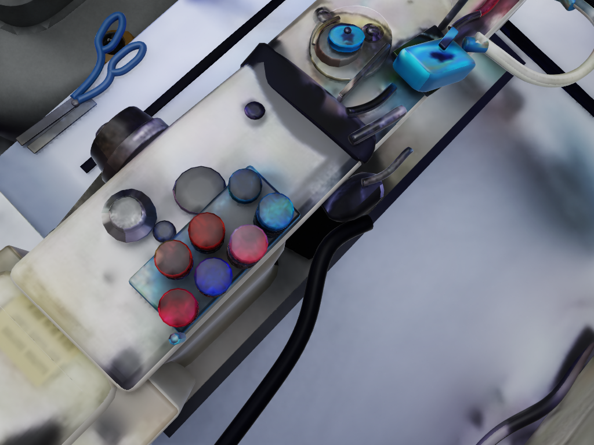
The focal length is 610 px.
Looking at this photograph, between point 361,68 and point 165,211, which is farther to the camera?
point 361,68

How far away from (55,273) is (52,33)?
854mm

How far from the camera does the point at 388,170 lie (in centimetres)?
37.5

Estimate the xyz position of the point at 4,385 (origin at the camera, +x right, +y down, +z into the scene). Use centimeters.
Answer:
(-16.1, 9.0, 33.8)

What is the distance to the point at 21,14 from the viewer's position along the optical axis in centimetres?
102.0

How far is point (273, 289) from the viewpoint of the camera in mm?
585

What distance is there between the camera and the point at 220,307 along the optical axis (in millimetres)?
395

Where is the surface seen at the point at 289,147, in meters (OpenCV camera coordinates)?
(-0.004, -0.046, 0.377)

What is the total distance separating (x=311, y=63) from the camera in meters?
0.389

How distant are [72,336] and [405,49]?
0.831 ft

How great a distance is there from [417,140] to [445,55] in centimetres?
26.5

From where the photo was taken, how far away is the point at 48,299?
345 millimetres

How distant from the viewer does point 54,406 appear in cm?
33.9

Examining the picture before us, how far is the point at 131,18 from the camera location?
1094 mm

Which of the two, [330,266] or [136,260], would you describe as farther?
[330,266]

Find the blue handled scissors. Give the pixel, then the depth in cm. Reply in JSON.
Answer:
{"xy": [83, 104], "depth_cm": 59.0}

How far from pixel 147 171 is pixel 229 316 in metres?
0.219

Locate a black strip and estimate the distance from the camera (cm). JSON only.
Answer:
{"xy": [542, 57], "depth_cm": 65.8}

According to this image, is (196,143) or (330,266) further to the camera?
(330,266)
